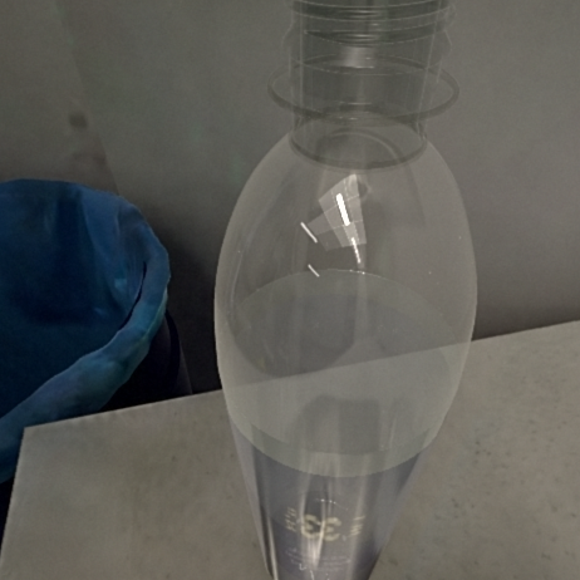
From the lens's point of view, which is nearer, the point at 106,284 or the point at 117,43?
the point at 117,43

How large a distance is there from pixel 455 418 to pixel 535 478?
0.231ft

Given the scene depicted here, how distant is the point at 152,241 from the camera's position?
587mm

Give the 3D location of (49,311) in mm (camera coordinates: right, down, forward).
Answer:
(-445, 51, 815)

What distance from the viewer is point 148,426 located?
0.336 meters

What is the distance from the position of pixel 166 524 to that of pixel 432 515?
18.4cm

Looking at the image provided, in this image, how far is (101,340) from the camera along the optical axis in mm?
846

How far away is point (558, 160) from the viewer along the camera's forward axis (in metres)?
0.438

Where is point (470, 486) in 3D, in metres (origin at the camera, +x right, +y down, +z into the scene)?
(0.131, 0.144, 0.290)

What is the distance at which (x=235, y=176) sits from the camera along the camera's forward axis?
68.3cm

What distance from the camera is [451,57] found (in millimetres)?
447

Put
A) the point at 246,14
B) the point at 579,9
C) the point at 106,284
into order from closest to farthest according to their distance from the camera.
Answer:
the point at 579,9, the point at 246,14, the point at 106,284

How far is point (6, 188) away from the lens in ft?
2.345

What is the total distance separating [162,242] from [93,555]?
689 mm

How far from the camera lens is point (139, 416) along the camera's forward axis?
1.126 ft

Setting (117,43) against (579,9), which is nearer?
(579,9)

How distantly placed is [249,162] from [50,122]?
36.9cm
